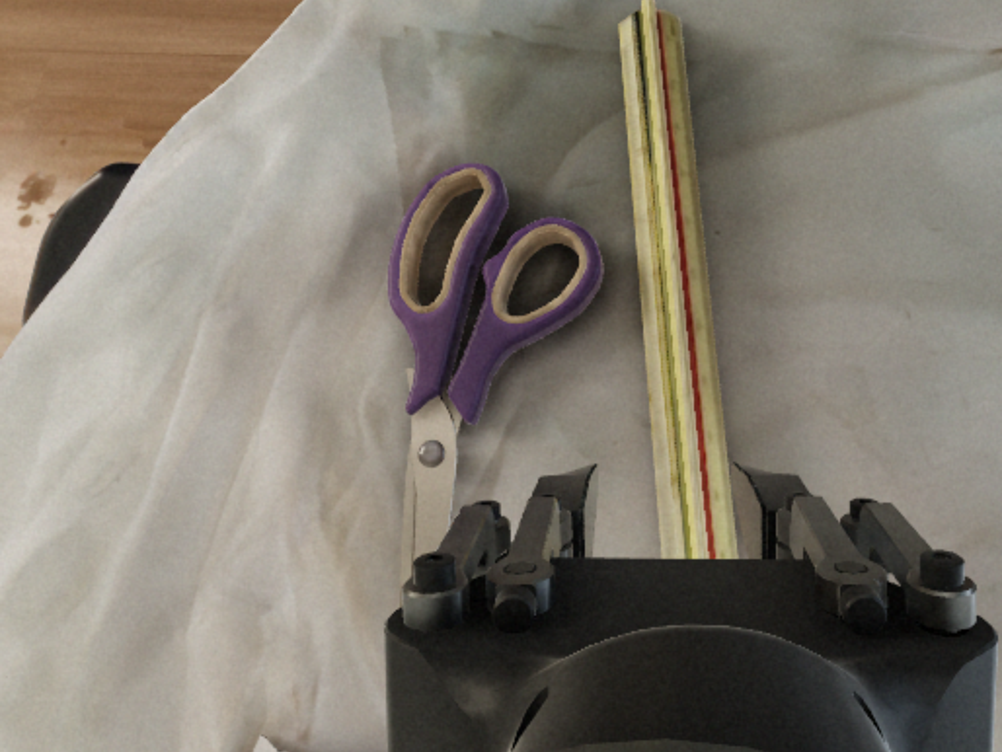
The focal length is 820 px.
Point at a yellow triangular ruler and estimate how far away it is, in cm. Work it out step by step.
Pixel: (650, 65)
Opposite edges: (639, 278), (707, 271)
Size in pixels = sqrt((707 - 639)^2 + (278 - 271)^2) = 68 px
Real size: about 2.5 cm
Distance = focal length * real size / size in pixels = 820 * 2.5 / 68 = 30.1 cm
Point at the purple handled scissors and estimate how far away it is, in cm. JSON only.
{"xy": [423, 488], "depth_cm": 28.2}
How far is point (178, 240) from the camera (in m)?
0.314
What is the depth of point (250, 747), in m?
0.270
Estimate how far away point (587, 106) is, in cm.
32.9
